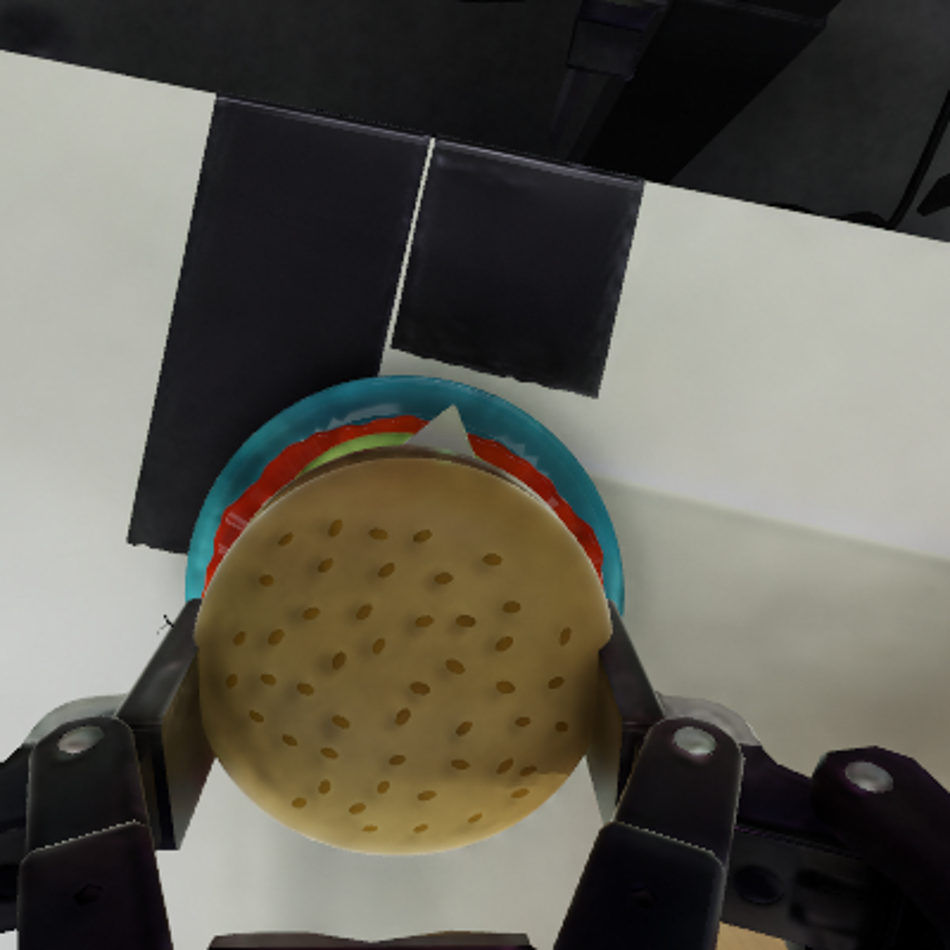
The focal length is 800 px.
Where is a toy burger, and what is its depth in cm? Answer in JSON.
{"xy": [447, 602], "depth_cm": 11.5}
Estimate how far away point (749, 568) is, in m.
0.191
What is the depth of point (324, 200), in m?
0.185
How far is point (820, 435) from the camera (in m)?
0.188
